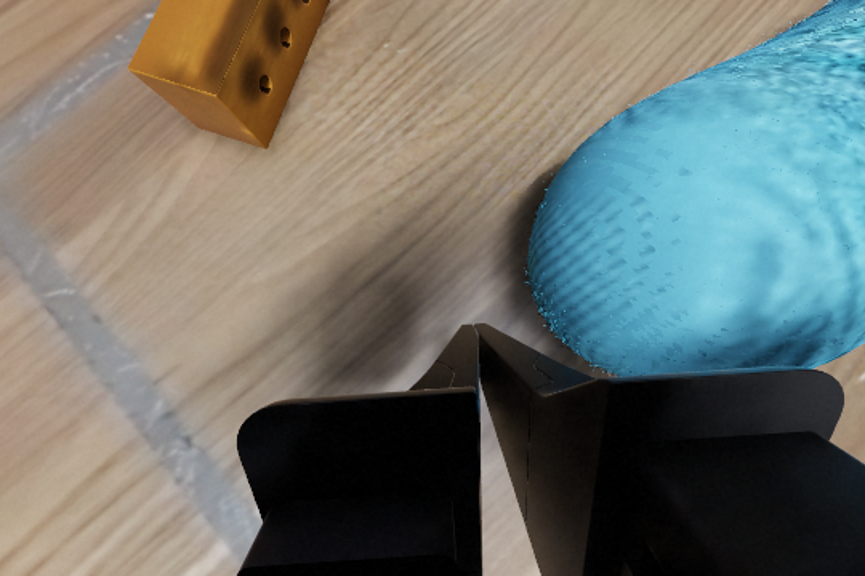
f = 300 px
1. How far must the end effector travel sideways and vertically to aim directly at the spot at 550,32 in metres?
0.054 to the right and 0.135 up
2. How far must the end effector travel sideways and vertically to aim directly at the spot at 346,240 in metres?
0.060 to the left and 0.025 up
3. How far forward of the tool tip is the spot at 550,32, along the tool axis in metres? Just the number.
0.113
4. What advance is still needed to bring the fingertips level with the spot at 346,240 in metres? Just the number.
0.062
